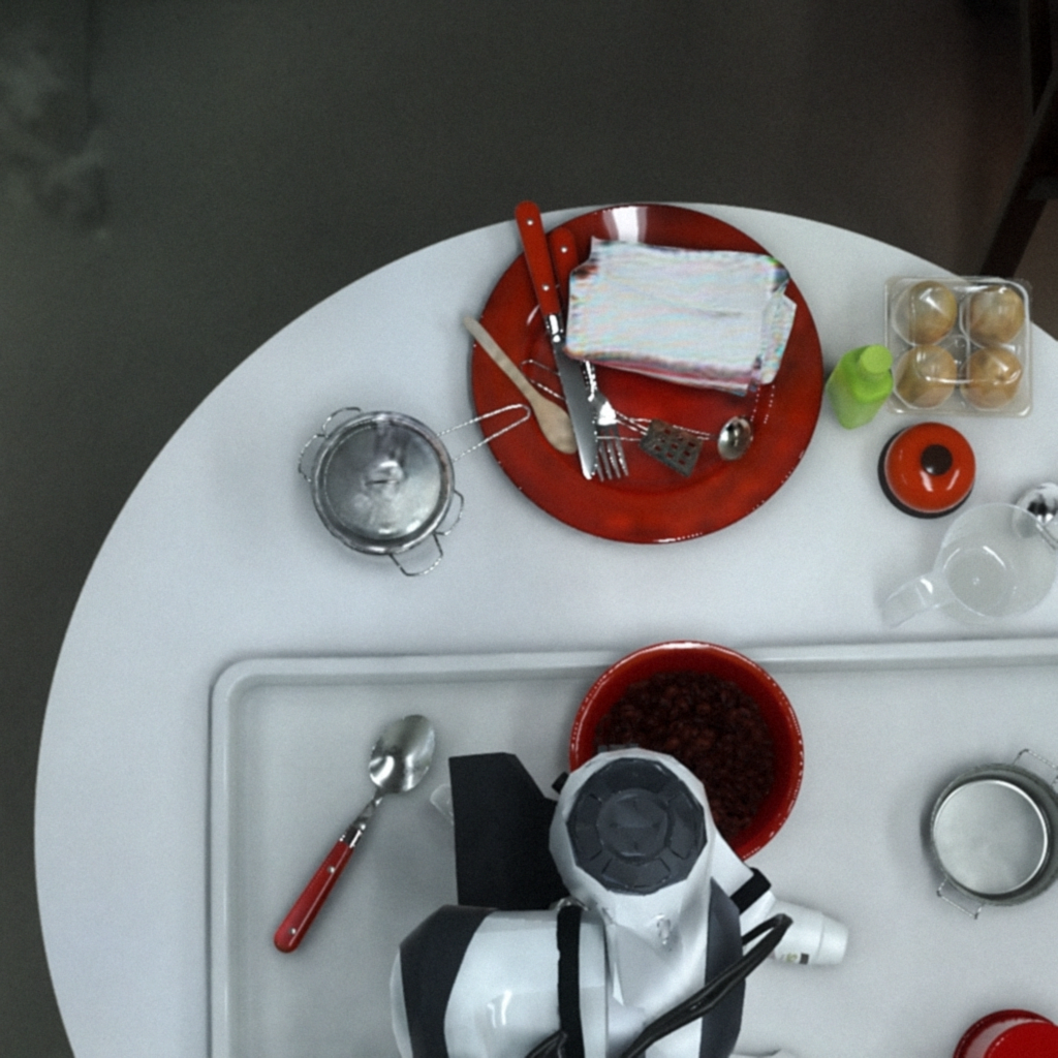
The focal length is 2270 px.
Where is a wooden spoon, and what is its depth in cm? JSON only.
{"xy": [546, 414], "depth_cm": 166.8}
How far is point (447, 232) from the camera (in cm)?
247.3
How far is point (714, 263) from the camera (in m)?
1.660
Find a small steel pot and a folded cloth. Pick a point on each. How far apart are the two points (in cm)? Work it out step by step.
Small steel pot: at (1010, 834), depth ≈ 161.6 cm
Folded cloth: at (672, 304), depth ≈ 165.7 cm
Offset in the image plane ≈ 45.0 cm
Depth offset = 165.7 − 161.6 = 4.1 cm
Distance = √(offset in the image plane² + depth offset²) = √(45.0² + 4.1²) = 45.2 cm
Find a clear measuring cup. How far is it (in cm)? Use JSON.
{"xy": [985, 545], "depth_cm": 165.9}
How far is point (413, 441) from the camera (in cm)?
158.4
